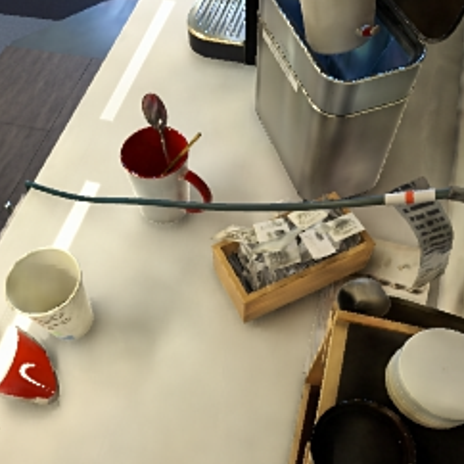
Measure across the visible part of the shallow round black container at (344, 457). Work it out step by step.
Real size ≈ 7.0 cm
Edges: (311, 450), (415, 450)
Size in the image = 415 - 311 = 104 px
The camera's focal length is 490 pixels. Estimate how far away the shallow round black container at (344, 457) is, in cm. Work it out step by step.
Depth = focal length * real size / size in the image = 490 * 7.0 / 104 = 33.0 cm
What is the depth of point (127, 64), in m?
0.892
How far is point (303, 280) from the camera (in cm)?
58.9
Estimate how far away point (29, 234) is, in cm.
72.8
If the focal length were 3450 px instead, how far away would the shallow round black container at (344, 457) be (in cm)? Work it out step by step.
Depth = focal length * real size / size in the image = 3450 * 7.0 / 104 = 232.2 cm
